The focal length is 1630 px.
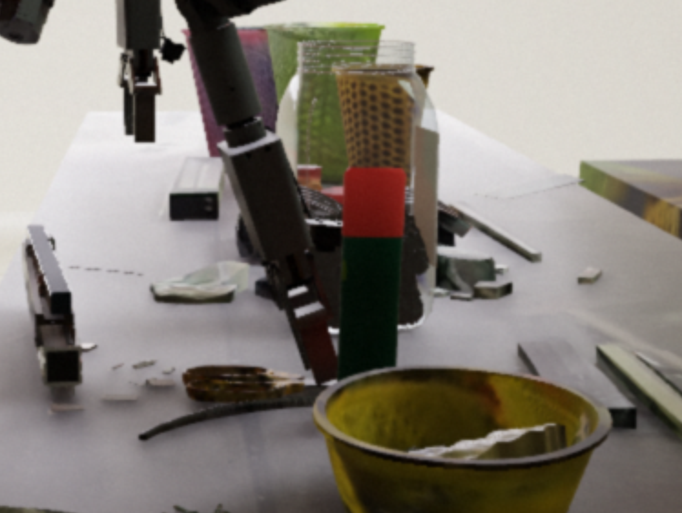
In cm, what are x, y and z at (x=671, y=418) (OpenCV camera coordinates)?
(25.5, 12.6, 129.0)

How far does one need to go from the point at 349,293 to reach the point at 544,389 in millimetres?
197

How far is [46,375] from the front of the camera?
53.78 inches

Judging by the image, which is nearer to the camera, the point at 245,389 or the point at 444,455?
the point at 444,455

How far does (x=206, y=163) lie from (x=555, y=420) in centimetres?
158.0

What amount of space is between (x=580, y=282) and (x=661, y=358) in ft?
1.360

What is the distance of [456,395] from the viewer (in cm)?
116.6

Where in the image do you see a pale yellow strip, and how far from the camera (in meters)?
[642,380], 1.386 meters

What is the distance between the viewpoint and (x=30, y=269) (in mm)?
1557

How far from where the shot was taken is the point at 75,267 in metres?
1.949

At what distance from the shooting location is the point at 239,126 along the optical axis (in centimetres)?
134.4

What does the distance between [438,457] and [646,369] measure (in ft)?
1.581

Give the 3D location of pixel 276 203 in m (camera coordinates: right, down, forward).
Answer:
(-0.052, -0.043, 1.320)

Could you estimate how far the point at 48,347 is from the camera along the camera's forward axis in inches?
53.64

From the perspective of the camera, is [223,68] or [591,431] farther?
[223,68]

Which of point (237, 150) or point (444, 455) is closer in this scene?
point (444, 455)

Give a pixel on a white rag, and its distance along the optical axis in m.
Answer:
(185, 293), 1.758 m

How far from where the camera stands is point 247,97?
133.1cm

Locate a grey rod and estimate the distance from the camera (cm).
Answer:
[487,229], 220.6 cm

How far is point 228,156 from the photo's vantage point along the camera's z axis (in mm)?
1317
